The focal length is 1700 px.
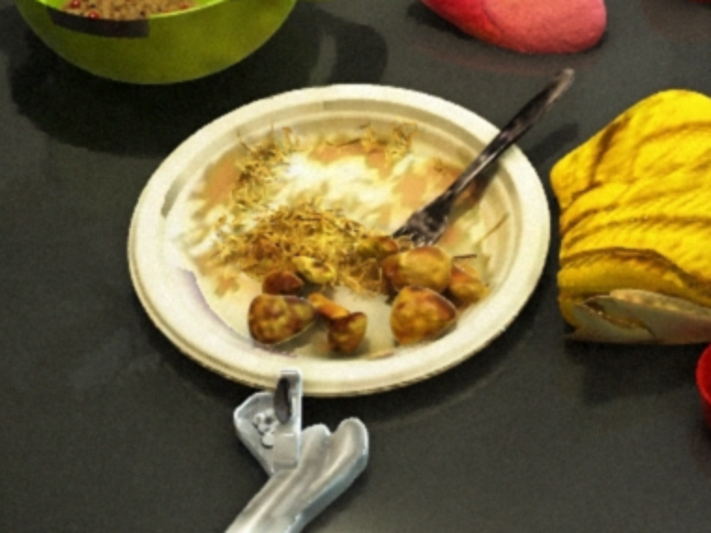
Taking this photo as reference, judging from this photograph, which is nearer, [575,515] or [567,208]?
[575,515]

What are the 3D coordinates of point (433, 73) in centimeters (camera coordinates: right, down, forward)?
(4.7, -11.6, 102.0)

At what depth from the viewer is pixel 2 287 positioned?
930mm

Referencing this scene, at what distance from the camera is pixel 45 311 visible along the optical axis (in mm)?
916

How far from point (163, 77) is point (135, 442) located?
237 mm

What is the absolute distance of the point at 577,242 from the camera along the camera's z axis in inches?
33.89

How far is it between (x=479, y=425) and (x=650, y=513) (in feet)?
0.31

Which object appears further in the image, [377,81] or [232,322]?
[377,81]

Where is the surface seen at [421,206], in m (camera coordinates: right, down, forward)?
(0.037, -0.033, 0.944)

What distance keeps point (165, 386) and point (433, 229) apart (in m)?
0.17

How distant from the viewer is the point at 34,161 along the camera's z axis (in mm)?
995

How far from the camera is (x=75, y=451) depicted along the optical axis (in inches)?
33.52

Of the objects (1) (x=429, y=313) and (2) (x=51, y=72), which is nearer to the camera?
(1) (x=429, y=313)

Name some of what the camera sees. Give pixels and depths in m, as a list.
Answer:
- plate [191,315]: 0.888 m
- white utensil [268,427]: 0.839 m
- brown food [281,240]: 0.922 m

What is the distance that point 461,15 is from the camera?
40.55 inches

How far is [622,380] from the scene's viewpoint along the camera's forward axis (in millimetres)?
855

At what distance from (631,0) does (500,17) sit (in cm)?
9.1

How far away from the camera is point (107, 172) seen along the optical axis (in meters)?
0.98
